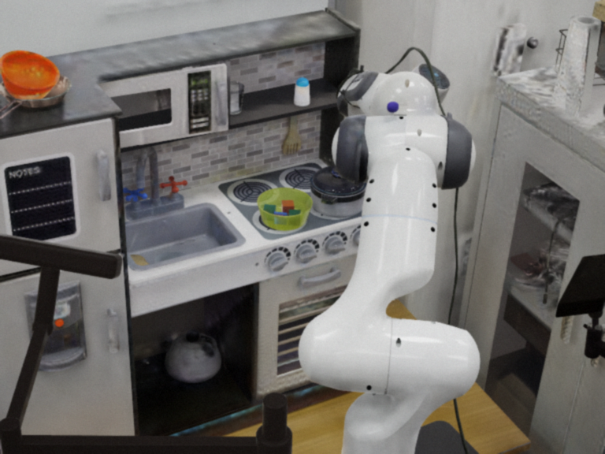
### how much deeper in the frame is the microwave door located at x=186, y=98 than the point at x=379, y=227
around 2.1 feet

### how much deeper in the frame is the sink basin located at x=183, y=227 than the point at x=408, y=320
around 2.7 feet

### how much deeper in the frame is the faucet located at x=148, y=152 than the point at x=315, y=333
around 2.4 feet

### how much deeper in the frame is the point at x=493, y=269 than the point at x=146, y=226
around 1.3 feet

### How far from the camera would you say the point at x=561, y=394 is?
around 8.5 feet

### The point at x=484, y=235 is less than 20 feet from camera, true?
yep

